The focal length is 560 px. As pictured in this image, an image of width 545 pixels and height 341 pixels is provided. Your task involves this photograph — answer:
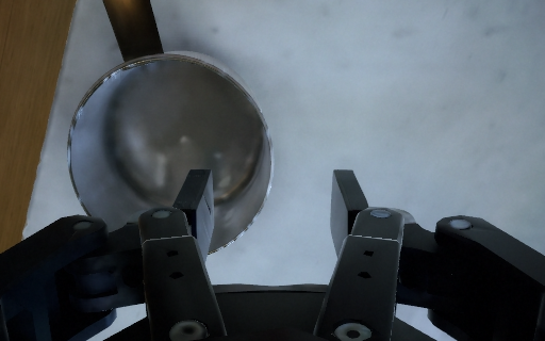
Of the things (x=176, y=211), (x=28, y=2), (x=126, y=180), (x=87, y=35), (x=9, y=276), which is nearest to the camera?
(x=9, y=276)

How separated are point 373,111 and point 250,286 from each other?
170mm

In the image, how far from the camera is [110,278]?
0.450 feet

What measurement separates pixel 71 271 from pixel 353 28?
0.17 m

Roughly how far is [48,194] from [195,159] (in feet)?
0.25

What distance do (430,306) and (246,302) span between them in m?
0.05

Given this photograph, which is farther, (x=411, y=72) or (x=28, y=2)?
(x=28, y=2)

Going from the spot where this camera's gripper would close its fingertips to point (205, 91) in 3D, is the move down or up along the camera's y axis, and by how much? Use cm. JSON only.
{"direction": "up", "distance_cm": 4.6}

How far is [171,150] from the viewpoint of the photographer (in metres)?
0.27

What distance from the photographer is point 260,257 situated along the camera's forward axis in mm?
293

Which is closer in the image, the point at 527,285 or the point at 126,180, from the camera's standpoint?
the point at 527,285

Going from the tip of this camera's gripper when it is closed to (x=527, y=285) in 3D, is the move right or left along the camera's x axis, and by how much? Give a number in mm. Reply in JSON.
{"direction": "right", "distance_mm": 50}

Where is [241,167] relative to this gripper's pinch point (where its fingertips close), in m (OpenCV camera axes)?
(-0.016, -0.010, 0.087)

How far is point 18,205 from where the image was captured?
127.8cm

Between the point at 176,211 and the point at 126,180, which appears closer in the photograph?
the point at 176,211

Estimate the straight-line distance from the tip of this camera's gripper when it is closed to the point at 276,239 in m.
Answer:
0.10

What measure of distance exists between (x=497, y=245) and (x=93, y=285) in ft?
0.31

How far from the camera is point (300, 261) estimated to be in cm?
29.4

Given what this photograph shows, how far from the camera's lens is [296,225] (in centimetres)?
28.7

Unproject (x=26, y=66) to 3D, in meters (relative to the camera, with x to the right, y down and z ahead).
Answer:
(-0.517, -0.218, 1.172)

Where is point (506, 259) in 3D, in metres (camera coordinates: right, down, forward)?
(0.049, 0.019, 0.117)

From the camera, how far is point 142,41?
21.4cm

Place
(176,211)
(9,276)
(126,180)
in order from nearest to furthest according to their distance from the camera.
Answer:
1. (9,276)
2. (176,211)
3. (126,180)

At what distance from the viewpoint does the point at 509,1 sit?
25.0 cm

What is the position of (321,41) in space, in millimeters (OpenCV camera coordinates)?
(23, -59, 256)

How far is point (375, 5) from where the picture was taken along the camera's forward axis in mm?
251
